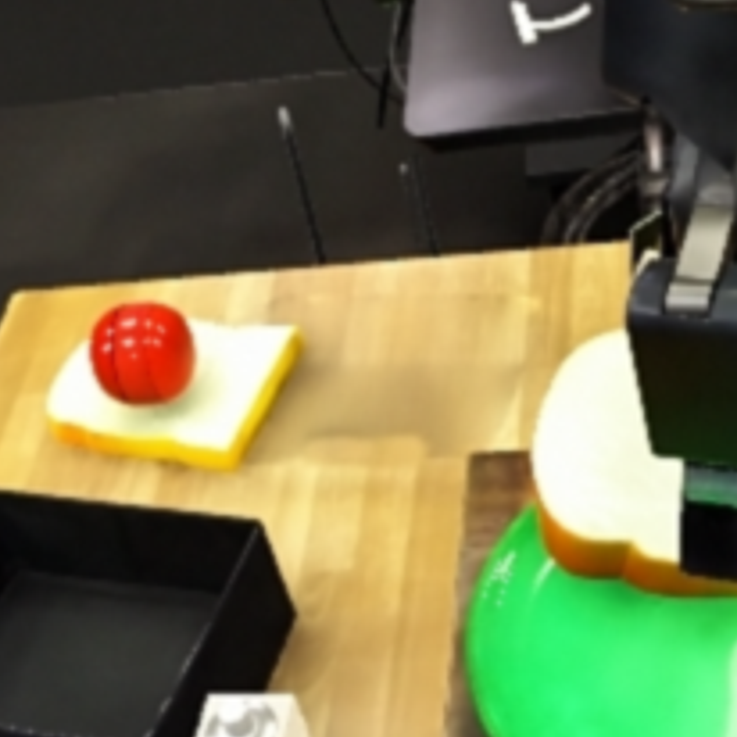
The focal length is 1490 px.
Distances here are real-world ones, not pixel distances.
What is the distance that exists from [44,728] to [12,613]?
8.2 cm

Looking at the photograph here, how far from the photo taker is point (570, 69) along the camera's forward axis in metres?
1.070

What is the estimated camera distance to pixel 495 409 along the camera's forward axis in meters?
0.819

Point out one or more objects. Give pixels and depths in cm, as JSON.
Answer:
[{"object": "black open box", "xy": [66, 599], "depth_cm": 76.2}, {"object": "bread slice", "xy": [230, 366], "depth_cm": 86.6}, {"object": "green plate", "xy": [627, 717], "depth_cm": 43.3}]

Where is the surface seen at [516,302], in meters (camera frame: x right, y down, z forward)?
(0.088, -0.038, 0.887)

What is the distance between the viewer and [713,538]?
1.283ft

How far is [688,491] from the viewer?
37.7 cm

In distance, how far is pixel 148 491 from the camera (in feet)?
2.701

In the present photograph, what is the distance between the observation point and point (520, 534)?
0.492 meters

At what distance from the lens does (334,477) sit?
80.3 centimetres

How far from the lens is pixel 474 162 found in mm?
2346

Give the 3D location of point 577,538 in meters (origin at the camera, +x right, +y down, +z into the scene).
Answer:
(0.066, 0.054, 0.466)
